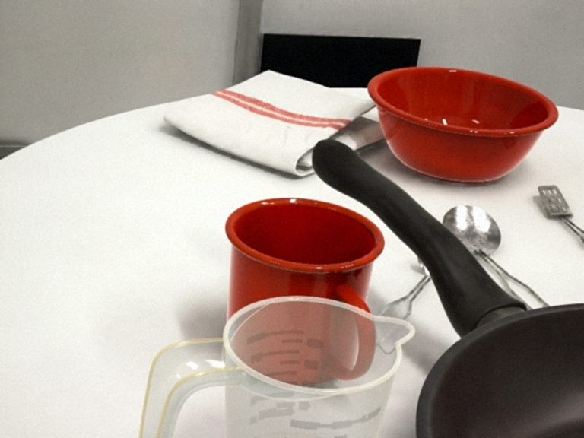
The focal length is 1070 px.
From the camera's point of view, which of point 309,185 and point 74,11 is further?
point 74,11

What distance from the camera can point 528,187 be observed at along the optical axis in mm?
928

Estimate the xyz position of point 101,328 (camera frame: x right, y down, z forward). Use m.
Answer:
(-0.115, 0.066, 0.648)

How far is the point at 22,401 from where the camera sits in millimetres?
574

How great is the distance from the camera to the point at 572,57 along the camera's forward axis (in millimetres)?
1418

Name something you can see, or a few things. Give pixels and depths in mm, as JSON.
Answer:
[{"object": "striped white napkin", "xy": [285, 113], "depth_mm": 984}, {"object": "clear jug", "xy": [332, 369], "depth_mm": 543}, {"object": "small slotted steel turner", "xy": [557, 213], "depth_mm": 870}, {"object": "small steel skimmer", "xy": [473, 213], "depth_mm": 816}, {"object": "red bowl", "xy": [484, 138], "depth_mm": 871}]

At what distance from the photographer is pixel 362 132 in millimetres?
971

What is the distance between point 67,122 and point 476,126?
0.529m

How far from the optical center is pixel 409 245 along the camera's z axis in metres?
0.643

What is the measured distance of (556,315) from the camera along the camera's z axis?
1.987 ft

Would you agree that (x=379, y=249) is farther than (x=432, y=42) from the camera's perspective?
No

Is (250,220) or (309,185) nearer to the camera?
(250,220)

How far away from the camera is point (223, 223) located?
0.799m

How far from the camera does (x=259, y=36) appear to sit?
128.9 centimetres

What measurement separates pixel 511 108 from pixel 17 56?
0.585 metres

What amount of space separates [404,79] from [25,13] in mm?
480

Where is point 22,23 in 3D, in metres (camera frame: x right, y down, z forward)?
(-0.308, -0.223, 1.226)

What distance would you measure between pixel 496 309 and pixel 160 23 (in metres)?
0.771
